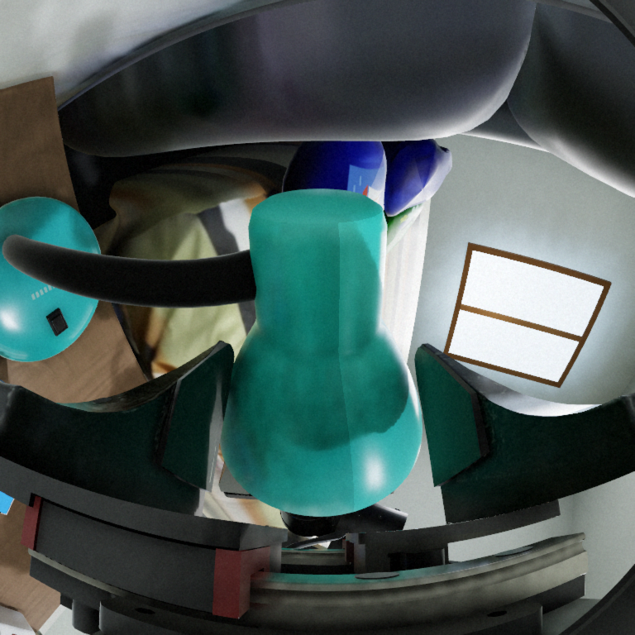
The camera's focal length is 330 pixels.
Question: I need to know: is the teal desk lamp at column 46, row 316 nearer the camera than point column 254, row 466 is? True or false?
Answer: False

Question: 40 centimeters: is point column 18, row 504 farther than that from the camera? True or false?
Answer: False

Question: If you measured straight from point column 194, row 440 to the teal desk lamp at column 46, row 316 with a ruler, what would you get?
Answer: ~19.7 centimeters

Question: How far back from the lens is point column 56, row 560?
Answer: ~2.3 centimeters

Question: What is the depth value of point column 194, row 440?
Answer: ~10.3 centimeters

